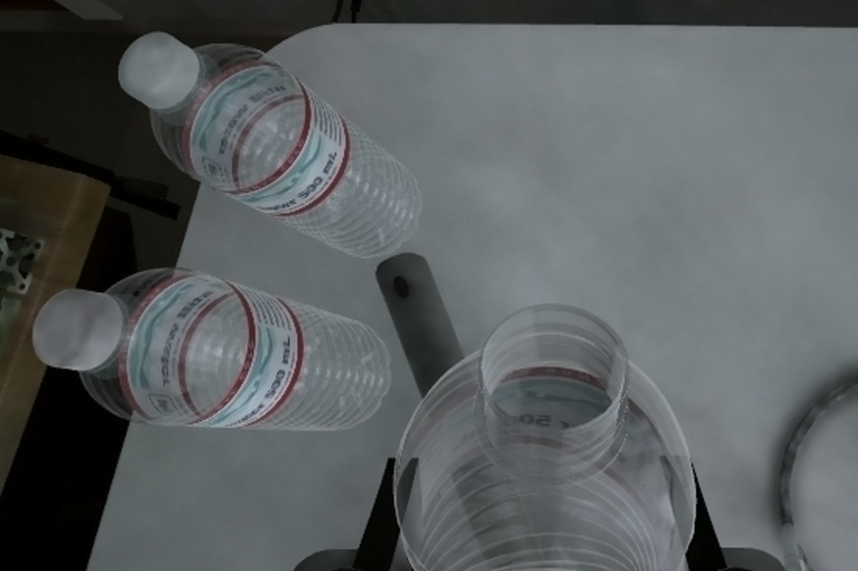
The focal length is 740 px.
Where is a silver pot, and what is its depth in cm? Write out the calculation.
Location: (407, 276)
Opposite edges: (397, 331), (447, 312)
Size in pixels = √((447 - 397)² + (331 - 312)²) = 53 px
Real size ≈ 2.3 cm
Distance from the camera = focal length · real size / size in pixels = 740 · 2.3 / 53 = 32.1 cm
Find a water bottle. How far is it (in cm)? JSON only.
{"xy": [239, 125], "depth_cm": 29.7}
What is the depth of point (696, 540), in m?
0.144
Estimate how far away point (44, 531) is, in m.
0.534
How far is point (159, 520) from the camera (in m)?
0.438
